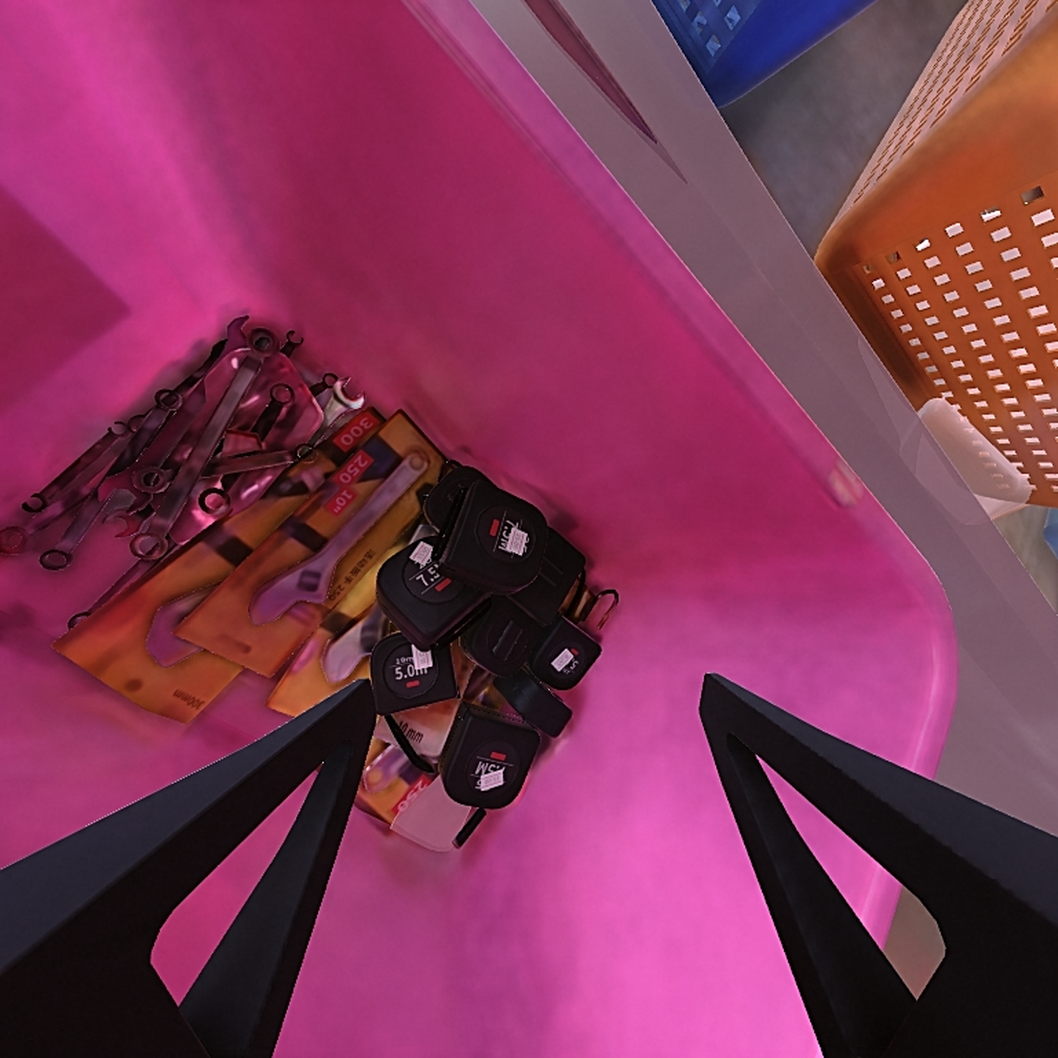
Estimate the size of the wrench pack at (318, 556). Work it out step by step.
Physical size ≈ 25.6 cm
Edge pixels: (219, 655), (432, 443)
Apparent size = √((432 − 219)² + (655 − 443)²) = 301 px
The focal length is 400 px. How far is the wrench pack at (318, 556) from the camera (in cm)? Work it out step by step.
Distance = focal length × physical size ÷ apparent size = 400 × 25.6 ÷ 301 = 34.0 cm
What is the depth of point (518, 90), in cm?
13.2
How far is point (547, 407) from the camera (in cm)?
24.9
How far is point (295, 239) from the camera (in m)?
0.25
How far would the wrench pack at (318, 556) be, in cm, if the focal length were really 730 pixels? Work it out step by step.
Distance = focal length × physical size ÷ apparent size = 730 × 25.6 ÷ 301 = 62.1 cm
